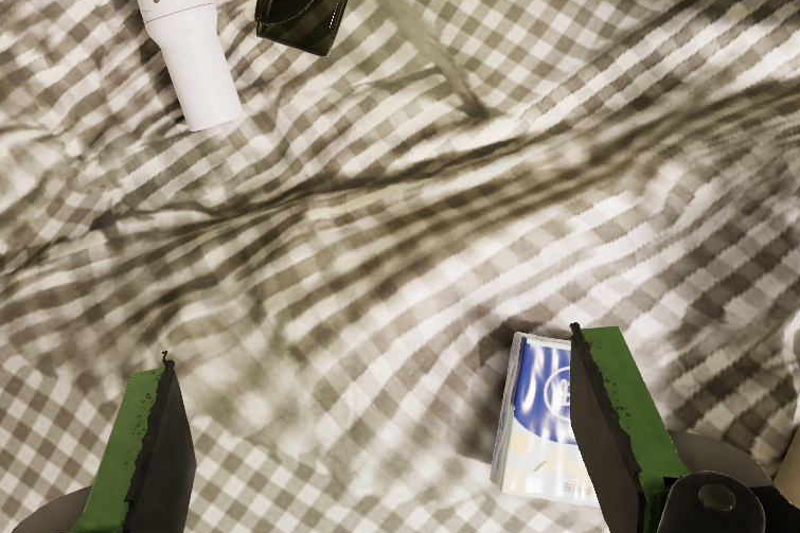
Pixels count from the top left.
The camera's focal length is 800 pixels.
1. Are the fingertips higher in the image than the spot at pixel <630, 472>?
Yes.
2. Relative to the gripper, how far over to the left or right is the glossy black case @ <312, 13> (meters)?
Just about 0.025 m to the left.
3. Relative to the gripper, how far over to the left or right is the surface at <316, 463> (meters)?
Just about 0.025 m to the left.
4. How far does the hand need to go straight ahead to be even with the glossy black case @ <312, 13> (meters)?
Roughly 0.338 m.
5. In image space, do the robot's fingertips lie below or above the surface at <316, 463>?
The robot's fingertips appear above the surface at <316, 463> in the photo.
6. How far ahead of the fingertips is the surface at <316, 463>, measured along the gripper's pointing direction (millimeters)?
The surface at <316, 463>: 193 mm.
